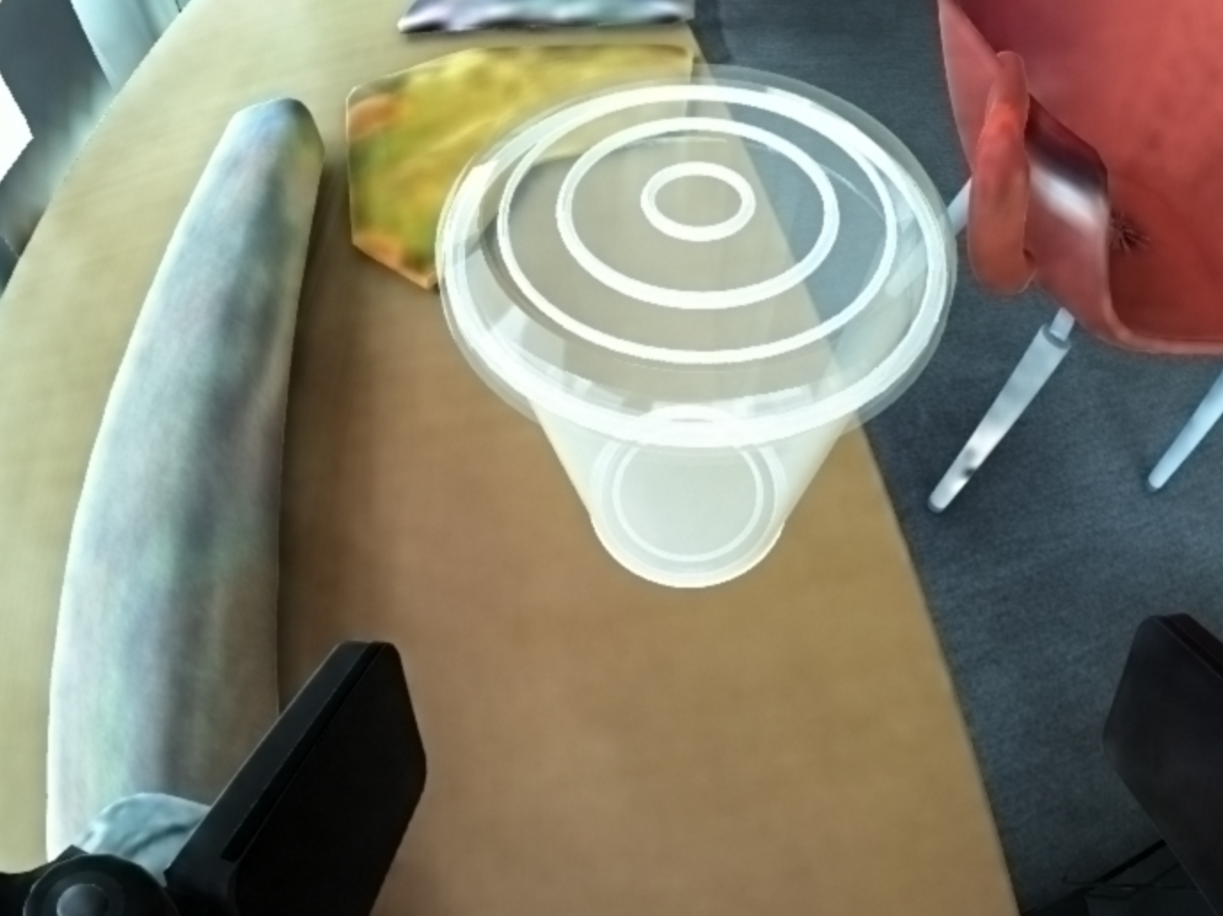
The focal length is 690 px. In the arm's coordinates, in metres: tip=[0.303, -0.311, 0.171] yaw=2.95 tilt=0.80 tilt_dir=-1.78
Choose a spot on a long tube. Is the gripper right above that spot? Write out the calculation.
Long tube: at (180, 694)
Where the gripper would land: (721, 737)
Offset right in the picture ≈ -0.143 m
Offset up in the picture ≈ -0.009 m, after correcting for the viewing angle (in raw pixels, the point is above the landing spot)
Picture right, in the arm's axes = (cos(yaw), sin(yaw)) = (cos(2.95), sin(2.95)) = (-0.982, 0.190)
Picture up, in the arm's axes = (-sin(yaw), cos(yaw)) = (-0.190, -0.982)
Move = offset right × picture right + offset up × picture up = -0.143 × (-0.982, 0.190) + (-0.009) × (-0.190, -0.982) = (0.142, -0.018) m
New position = tip + move = (0.303, -0.311) + (0.142, -0.018) = (0.445, -0.329) m
Length of the move = √(0.142² + (-0.018)²) = 0.143 m
Lined up (within 0.02 m)? 0.143 ≥ 0.02, so no
